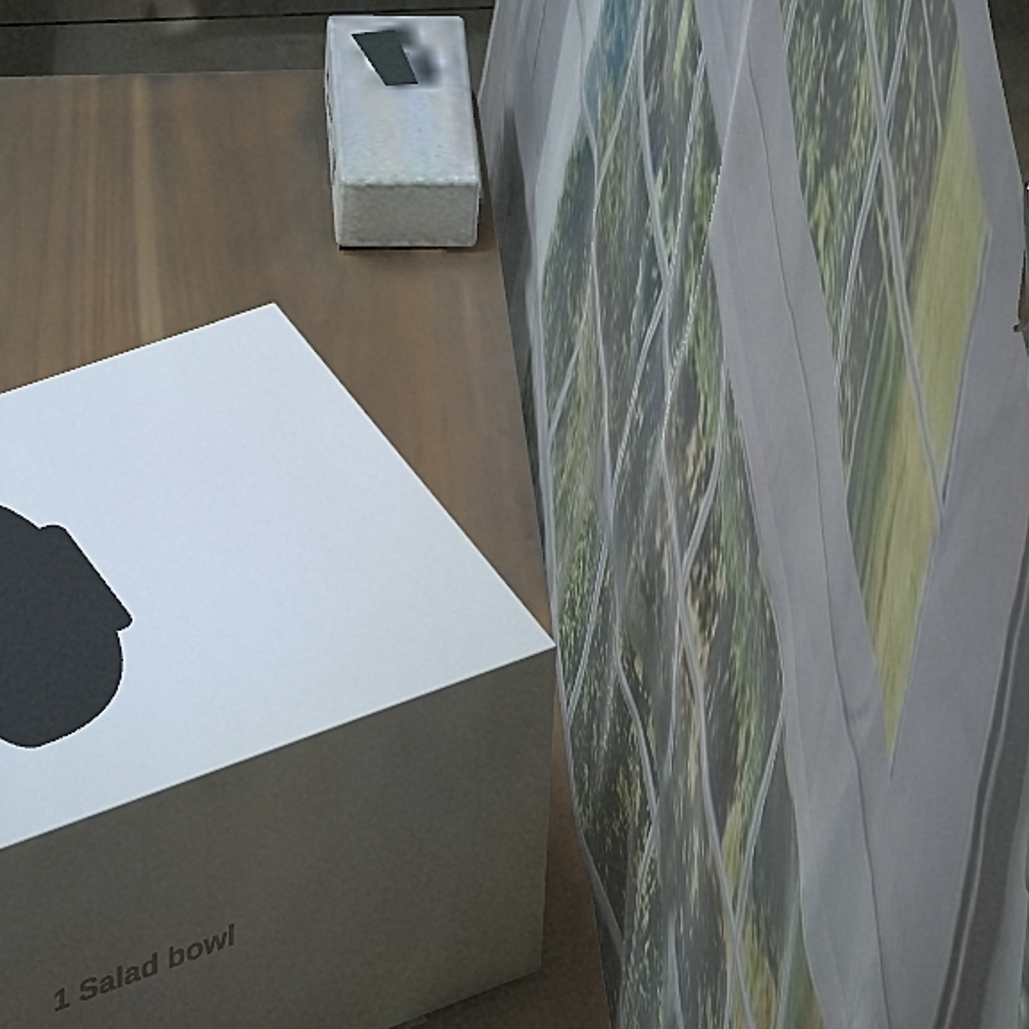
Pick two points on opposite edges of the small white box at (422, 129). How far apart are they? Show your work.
True size ≈ 7.5 cm
Edge pixels: (328, 137), (475, 126)
Apparent size = √((475 - 328)² + (137 - 126)²) = 147 px
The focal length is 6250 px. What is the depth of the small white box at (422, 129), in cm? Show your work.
Depth = focal length × true size / apparent size = 6250 × 7.5 / 147 = 318.9 cm
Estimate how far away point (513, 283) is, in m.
3.232
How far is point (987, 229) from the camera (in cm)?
192.9
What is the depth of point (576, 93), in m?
3.054
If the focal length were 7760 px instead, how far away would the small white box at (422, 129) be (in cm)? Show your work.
Depth = focal length × true size / apparent size = 7760 × 7.5 / 147 = 395.9 cm
